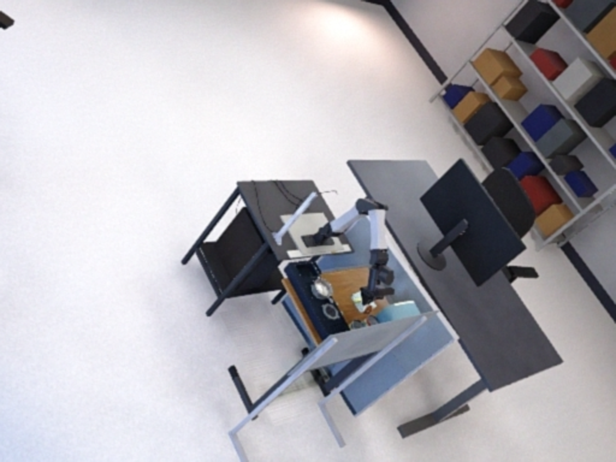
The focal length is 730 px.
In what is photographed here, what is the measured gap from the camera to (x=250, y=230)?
3.707 m

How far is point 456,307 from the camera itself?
3.861m

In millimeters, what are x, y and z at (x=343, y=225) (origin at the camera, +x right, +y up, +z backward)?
(169, 26, -3464)

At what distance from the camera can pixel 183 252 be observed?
159.22 inches

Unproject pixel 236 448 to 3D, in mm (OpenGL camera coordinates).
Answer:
(-337, -1024, -3431)

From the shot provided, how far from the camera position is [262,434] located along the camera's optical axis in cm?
357.8

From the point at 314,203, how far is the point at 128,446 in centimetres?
151.0

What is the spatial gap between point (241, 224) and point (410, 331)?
3.369 feet

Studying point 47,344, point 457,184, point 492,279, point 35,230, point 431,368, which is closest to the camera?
point 47,344

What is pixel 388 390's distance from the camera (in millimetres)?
3802

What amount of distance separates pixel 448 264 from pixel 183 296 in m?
1.471

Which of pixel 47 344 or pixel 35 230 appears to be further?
pixel 35 230

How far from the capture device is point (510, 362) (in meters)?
3.822

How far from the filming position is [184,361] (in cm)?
359.0

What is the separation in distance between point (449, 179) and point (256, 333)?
1337mm

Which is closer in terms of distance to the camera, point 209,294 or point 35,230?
point 35,230

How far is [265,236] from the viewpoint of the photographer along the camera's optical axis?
345.7 cm

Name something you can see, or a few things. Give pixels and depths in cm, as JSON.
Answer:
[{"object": "dark navy toy stove", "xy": [295, 271], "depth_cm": 332.9}]
